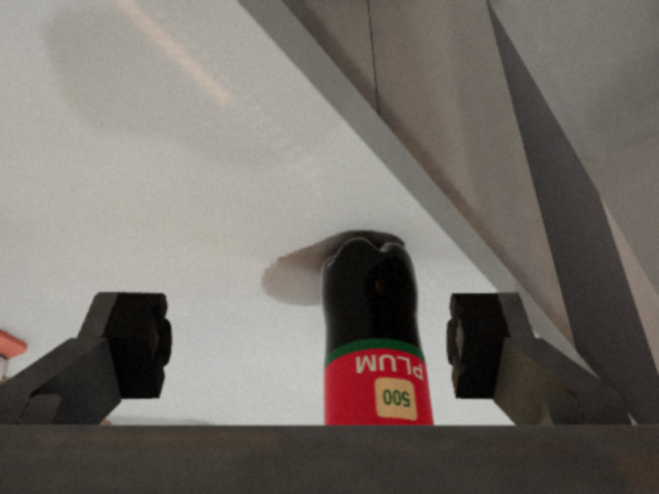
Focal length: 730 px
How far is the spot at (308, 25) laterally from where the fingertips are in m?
left: 0.009 m
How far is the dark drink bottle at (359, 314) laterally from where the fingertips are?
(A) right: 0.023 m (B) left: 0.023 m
A
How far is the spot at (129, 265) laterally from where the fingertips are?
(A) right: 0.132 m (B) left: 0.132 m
B
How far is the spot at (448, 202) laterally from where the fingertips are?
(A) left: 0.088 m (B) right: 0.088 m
B
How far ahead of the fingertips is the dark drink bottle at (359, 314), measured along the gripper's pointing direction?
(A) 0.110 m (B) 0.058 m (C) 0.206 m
C
